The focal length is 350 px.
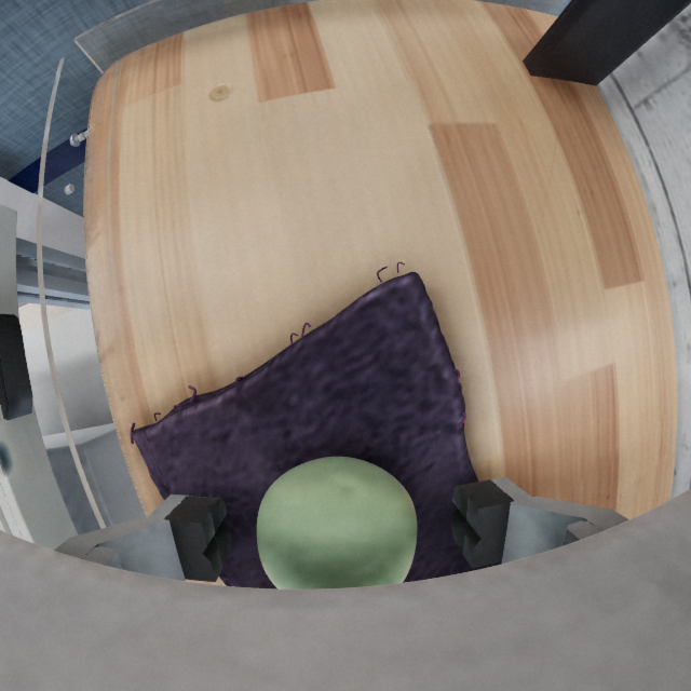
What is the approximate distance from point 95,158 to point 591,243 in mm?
207

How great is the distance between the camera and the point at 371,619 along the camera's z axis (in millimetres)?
29

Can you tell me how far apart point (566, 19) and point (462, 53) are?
5.0 cm

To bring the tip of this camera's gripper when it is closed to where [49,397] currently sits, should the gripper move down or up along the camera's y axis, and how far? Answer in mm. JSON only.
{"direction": "down", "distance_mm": 38}

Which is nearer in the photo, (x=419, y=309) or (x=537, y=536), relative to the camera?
(x=537, y=536)

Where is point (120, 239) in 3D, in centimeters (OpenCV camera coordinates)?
(-8.3, -3.9, 10.6)

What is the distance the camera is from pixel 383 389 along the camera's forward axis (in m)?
0.10

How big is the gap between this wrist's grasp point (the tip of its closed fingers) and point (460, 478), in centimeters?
3.8

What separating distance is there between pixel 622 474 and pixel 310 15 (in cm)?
25.0

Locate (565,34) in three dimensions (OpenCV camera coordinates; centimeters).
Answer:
(8.6, -12.2, 7.7)

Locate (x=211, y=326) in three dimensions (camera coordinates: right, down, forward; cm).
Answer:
(-4.4, -0.6, 10.8)

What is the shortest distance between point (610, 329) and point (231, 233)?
0.488 feet

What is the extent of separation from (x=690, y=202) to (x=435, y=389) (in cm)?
14.2

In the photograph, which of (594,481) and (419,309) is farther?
(594,481)

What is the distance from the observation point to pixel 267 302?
10.9cm

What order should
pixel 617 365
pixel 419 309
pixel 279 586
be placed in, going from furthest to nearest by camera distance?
pixel 617 365 > pixel 419 309 > pixel 279 586

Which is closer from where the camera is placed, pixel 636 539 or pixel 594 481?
pixel 636 539

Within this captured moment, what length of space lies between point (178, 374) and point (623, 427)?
179 mm

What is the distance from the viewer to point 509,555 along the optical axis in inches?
2.65

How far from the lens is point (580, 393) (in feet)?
0.37

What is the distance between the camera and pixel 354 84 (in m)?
0.11

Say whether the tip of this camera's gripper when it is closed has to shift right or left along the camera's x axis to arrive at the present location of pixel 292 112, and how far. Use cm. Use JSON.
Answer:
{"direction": "left", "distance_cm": 1.8}

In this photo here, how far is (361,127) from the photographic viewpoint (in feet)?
0.35

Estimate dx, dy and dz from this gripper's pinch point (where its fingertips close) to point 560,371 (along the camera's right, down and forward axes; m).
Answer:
(0.082, -0.037, 0.026)

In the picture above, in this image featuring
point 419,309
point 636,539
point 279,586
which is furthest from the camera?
point 419,309

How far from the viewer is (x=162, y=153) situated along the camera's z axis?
0.11 metres

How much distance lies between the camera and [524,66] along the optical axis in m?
0.11
